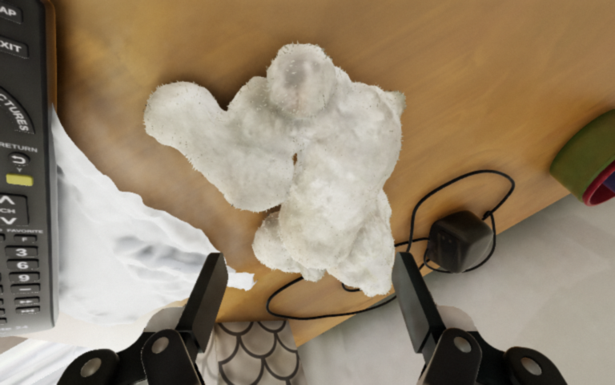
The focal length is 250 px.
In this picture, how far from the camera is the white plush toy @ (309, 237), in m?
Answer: 0.139 meters
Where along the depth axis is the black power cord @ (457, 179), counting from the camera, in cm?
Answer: 25.4 centimeters
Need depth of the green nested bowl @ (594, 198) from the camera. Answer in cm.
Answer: 32.0 centimeters
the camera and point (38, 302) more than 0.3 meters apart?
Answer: no
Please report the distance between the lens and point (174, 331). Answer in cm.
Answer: 8.5 centimeters
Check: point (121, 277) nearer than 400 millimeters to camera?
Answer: yes
